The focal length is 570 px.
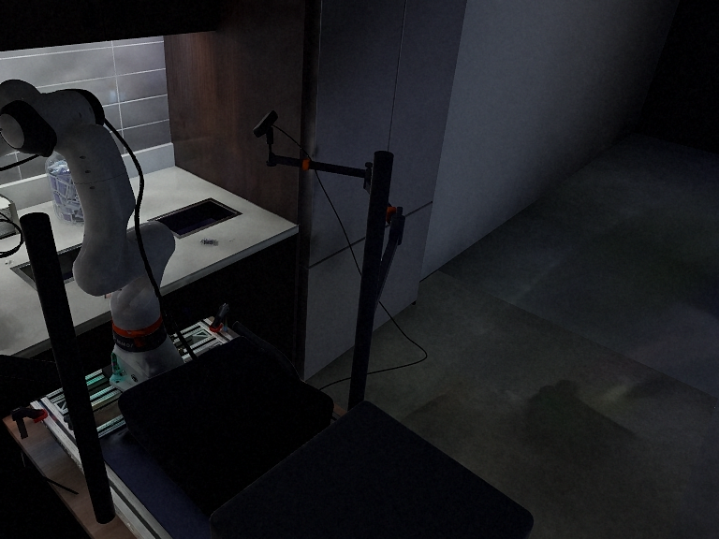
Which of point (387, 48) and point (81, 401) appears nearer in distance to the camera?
point (81, 401)

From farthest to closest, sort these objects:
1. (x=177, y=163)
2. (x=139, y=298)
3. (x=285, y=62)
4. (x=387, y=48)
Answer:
(x=177, y=163) → (x=387, y=48) → (x=285, y=62) → (x=139, y=298)

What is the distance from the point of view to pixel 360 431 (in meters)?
1.159

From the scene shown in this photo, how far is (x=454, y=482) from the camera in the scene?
107.0 cm

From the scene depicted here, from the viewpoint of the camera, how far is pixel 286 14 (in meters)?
1.784

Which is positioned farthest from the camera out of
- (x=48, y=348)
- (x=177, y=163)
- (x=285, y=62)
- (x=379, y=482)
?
(x=177, y=163)

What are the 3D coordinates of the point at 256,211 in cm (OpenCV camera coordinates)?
(-39.5, -22.0, 217.7)

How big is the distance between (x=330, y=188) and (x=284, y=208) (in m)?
0.186

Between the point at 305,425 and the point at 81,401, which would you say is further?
the point at 305,425

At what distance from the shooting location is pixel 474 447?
2395mm

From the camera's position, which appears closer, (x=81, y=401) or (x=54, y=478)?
(x=81, y=401)

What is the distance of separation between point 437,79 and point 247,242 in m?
1.121

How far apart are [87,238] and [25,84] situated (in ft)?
1.154

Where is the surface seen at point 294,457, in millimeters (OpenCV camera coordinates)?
(-125, 359, 1092)

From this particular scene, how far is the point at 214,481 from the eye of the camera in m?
1.085

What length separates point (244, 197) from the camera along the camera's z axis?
225.4 cm

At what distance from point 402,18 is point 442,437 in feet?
5.508

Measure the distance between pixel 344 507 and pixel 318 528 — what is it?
2.39 inches

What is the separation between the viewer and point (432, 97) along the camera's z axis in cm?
246.2

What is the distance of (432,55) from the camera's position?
7.650 feet

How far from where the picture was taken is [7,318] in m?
1.524

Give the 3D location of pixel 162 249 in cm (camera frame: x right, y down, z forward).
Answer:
(-46.1, -4.7, 133.5)

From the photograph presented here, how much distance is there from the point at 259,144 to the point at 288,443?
48.18 inches
